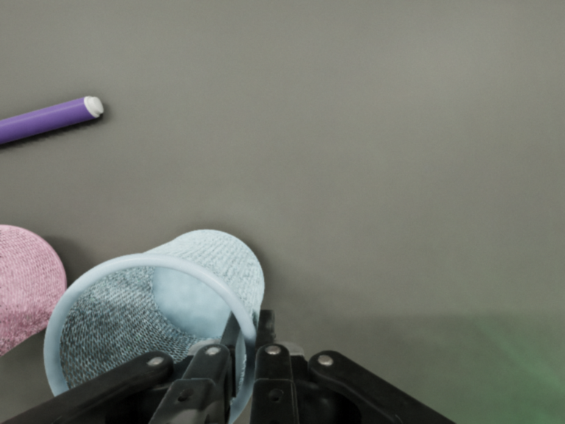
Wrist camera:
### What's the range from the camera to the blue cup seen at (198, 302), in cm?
around 22.9 cm

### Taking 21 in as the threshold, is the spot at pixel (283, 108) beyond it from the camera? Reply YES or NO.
NO

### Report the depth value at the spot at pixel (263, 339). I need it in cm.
around 12.6 cm

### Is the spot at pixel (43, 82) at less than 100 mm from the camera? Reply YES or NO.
NO

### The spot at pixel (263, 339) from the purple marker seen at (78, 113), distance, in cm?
around 20.8 cm

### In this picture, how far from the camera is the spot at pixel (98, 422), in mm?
around 89 mm

